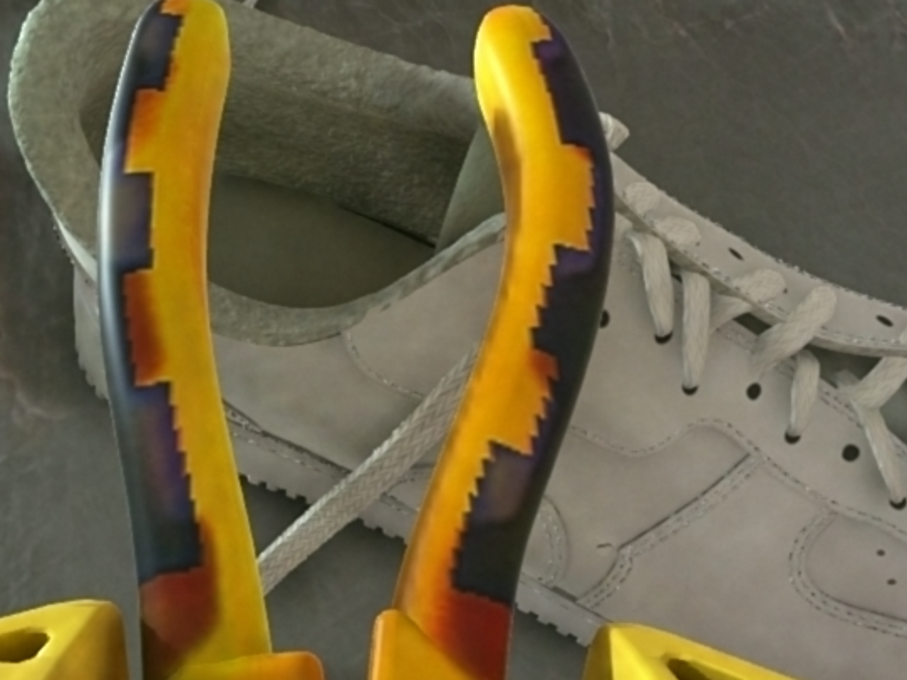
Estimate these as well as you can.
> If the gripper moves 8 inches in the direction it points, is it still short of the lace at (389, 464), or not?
No
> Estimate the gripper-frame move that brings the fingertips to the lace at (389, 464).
Right: 0.1 inches, down: 2.0 inches, forward: 4.2 inches
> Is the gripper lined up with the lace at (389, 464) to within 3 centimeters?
No
